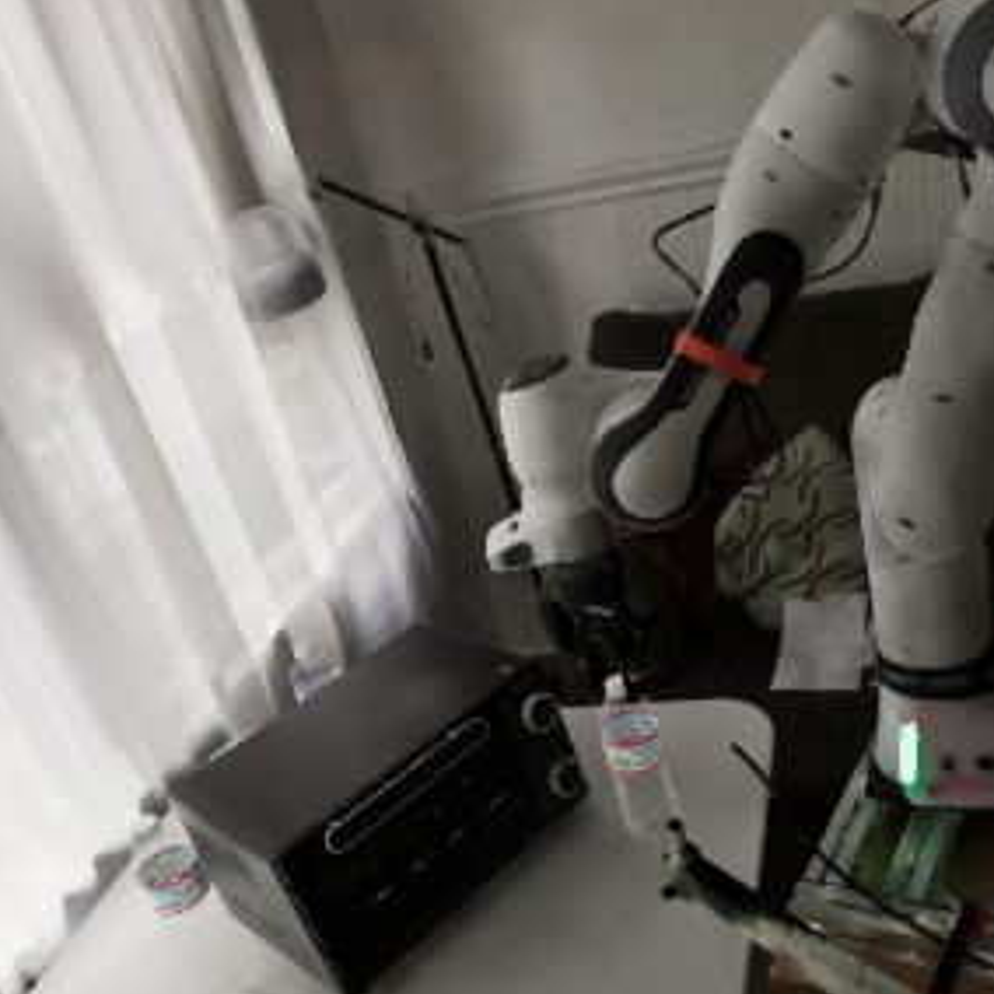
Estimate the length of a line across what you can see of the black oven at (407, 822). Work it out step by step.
Real span: about 28.6 cm
Edges: (317, 689), (461, 902)
Apparent span = sqrt((461 - 317)^2 + (902 - 689)^2) = 257 px
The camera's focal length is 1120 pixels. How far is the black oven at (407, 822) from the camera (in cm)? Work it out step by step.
Depth = focal length * real span / apparent span = 1120 * 28.6 / 257 = 124.6 cm
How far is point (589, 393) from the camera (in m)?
0.983
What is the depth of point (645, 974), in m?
1.076
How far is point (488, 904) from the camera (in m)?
1.204
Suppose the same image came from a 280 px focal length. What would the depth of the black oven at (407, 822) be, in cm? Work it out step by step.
Depth = focal length * real span / apparent span = 280 * 28.6 / 257 = 31.2 cm
